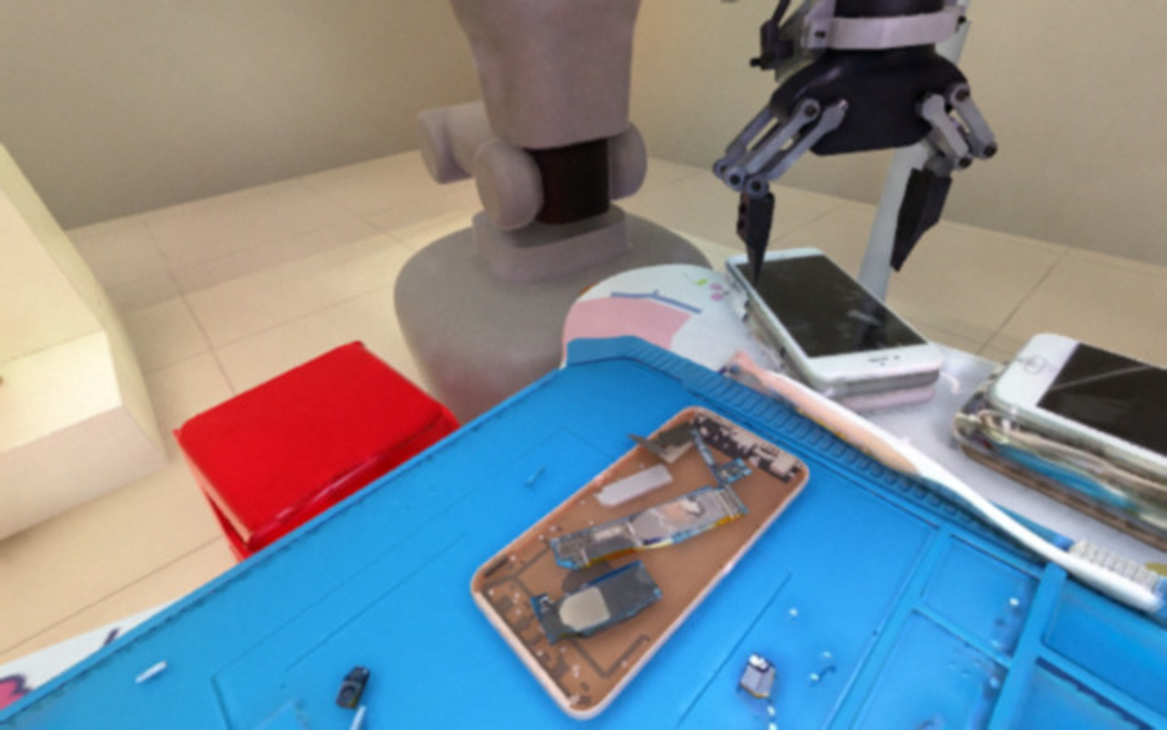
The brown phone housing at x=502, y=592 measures 0.076 metres across.
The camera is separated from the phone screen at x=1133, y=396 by 0.224 metres.
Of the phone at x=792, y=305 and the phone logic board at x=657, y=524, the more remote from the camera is the phone.
